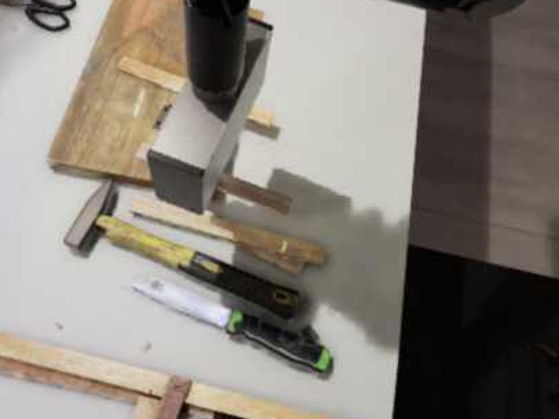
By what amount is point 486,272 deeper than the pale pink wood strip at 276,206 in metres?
0.50 metres
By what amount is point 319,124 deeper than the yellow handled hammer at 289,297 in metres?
0.12 metres
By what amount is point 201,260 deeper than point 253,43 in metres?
0.14 metres
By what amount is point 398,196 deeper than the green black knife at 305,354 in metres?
0.11 metres
